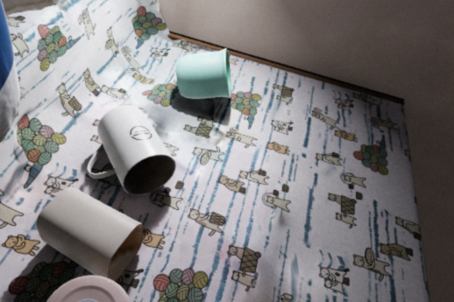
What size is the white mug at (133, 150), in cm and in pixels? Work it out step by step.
Actual size ≈ 12.4 cm
Edges: (98, 135), (175, 168)
Size in the image = √((175 - 98)² + (168 - 135)²) = 84 px
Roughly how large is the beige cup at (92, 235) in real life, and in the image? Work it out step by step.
Actual size ≈ 12.6 cm
Edges: (42, 208), (133, 257)
Size in the image = √((133 - 42)² + (257 - 208)²) = 103 px
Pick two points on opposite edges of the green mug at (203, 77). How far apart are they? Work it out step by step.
Actual size ≈ 7.8 cm
Edges: (201, 52), (205, 98)
Size in the image = √((205 - 201)² + (98 - 52)²) = 46 px
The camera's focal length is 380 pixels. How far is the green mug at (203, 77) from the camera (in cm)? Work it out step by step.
Distance = focal length · actual size / size in the image = 380 · 7.8 / 46 = 64.4 cm
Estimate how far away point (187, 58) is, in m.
0.660
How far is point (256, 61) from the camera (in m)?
0.828
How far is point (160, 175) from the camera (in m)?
0.563
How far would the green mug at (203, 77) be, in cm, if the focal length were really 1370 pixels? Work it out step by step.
Distance = focal length · actual size / size in the image = 1370 · 7.8 / 46 = 232.3 cm
